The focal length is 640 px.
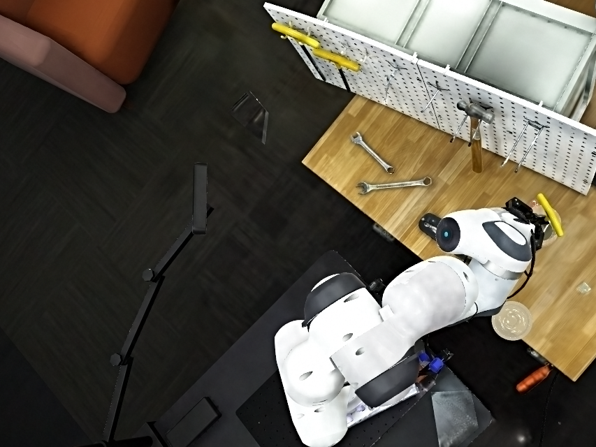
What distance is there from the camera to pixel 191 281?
2720mm

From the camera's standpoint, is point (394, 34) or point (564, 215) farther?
point (564, 215)

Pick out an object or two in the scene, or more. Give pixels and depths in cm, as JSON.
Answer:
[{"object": "round dish", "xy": [520, 322], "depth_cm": 154.2}, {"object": "hammer", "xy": [472, 112], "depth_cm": 133.6}]

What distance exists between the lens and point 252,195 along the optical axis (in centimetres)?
270.5

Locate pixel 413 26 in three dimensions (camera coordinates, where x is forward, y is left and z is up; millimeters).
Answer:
(1392, -252, 429)

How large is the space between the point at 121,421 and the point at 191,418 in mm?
1092

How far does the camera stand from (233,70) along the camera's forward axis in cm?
286.3

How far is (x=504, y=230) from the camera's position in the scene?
4.010 ft

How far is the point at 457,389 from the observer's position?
1574 mm

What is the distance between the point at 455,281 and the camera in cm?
100.7

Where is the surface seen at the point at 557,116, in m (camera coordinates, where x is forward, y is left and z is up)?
(1.228, -0.498, 0.205)

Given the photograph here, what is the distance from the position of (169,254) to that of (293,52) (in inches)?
57.55

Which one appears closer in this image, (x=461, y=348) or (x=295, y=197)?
(x=461, y=348)

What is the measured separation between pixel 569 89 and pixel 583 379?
1273 mm

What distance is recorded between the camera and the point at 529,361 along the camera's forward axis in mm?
2215

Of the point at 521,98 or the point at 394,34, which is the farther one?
the point at 394,34

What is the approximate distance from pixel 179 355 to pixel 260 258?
0.528 m

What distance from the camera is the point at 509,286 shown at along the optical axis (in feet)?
4.022
